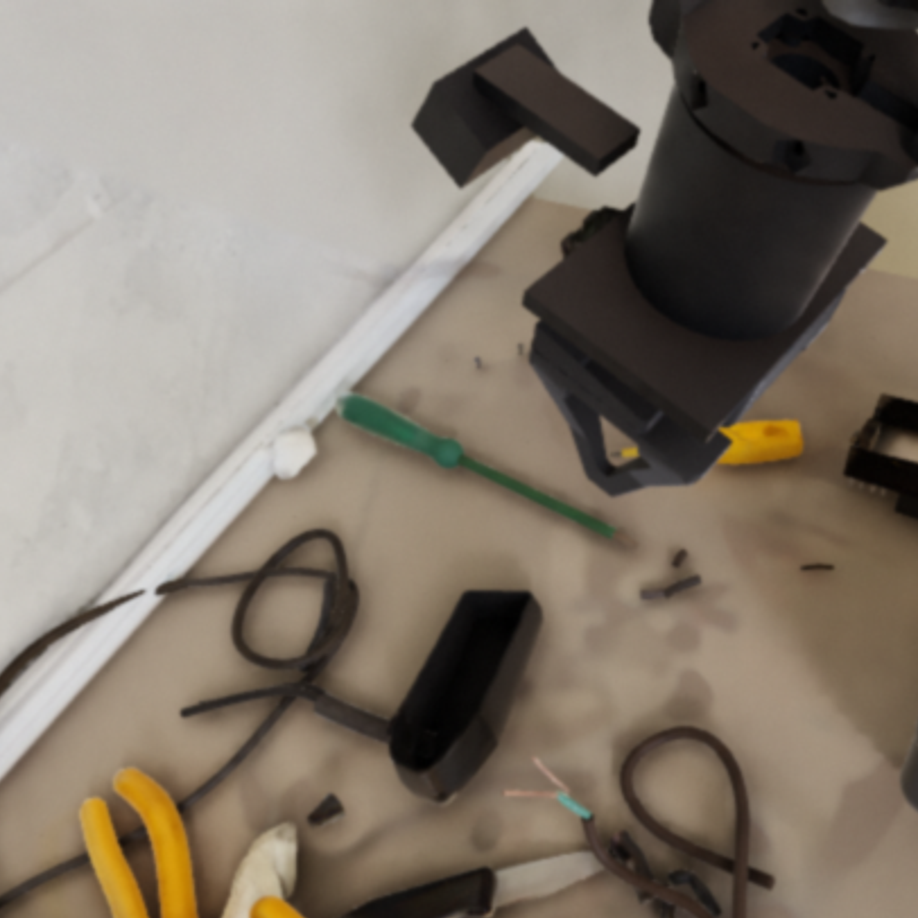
Operator: The black plastic casing: how wide?
A. 5.0 centimetres B. 22.8 centimetres C. 2.3 centimetres D. 10.6 centimetres
Robot: A
Operator: How long would the black plastic casing be if I held it up to a ruler?
A. 41.0 centimetres B. 75.6 centimetres C. 12.0 centimetres D. 22.2 centimetres
Robot: C
Operator: What's the distance between the small knife @ (387, 916) and the black plastic casing @ (469, 706)?
A. 5.4 centimetres B. 1.3 centimetres C. 10.9 centimetres D. 2.6 centimetres
Robot: C
Operator: Distance from camera: which is greater, the small knife or the white cable trunking strip @ (109, 631)?
A. the small knife B. the white cable trunking strip
Robot: B
